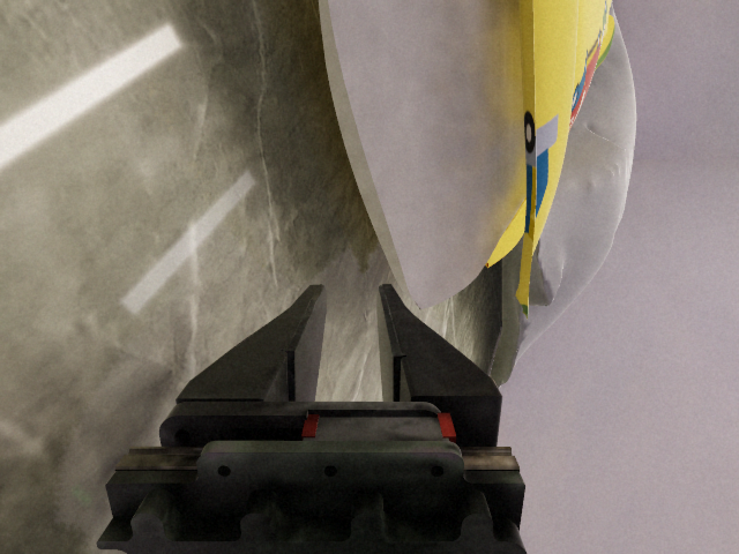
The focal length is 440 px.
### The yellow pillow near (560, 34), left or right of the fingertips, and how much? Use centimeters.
right 8.8 cm

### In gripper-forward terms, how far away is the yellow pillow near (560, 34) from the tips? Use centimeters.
approx. 4.7 cm

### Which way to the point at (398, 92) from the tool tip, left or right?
right

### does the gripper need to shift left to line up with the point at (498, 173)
no

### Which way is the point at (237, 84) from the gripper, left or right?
left

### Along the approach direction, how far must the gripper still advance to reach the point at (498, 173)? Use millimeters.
approx. 63 mm

